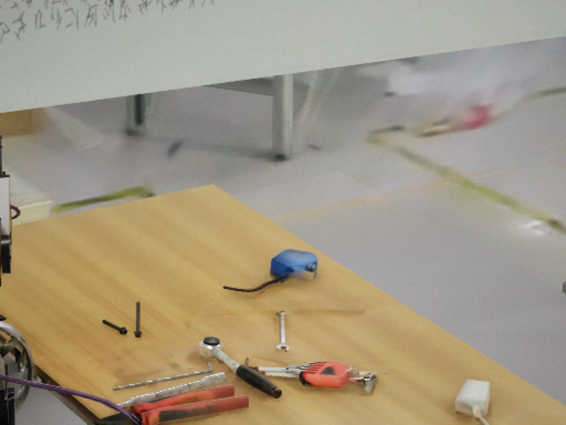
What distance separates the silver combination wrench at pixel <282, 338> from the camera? approximately 3.25 metres
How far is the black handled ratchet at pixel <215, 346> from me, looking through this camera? approximately 3.19 metres
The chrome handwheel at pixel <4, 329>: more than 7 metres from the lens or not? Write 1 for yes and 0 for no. 0
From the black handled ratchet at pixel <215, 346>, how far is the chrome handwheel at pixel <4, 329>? approximately 0.31 metres
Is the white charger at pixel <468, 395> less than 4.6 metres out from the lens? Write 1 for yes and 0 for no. 1
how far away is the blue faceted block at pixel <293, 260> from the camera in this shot approximately 3.45 metres
